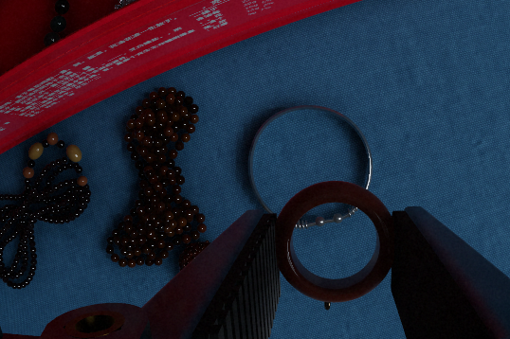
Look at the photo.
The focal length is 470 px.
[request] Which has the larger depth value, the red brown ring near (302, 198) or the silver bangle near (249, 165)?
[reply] The silver bangle
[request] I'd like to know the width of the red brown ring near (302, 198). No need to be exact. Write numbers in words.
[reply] Three centimetres
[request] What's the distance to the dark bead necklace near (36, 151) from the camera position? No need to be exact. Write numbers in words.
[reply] Nineteen centimetres
